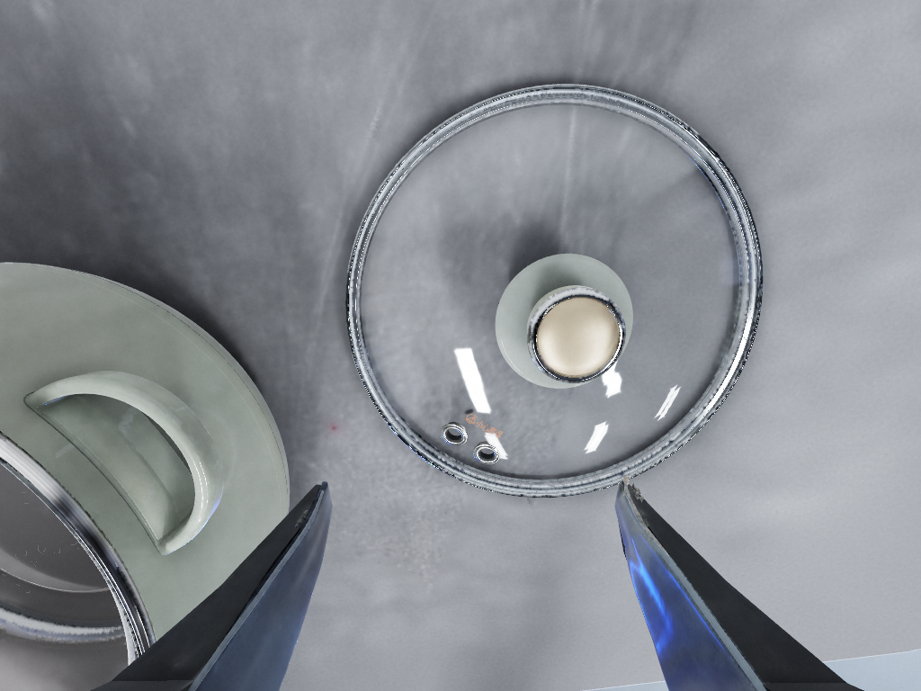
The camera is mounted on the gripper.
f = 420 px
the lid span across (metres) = 0.233
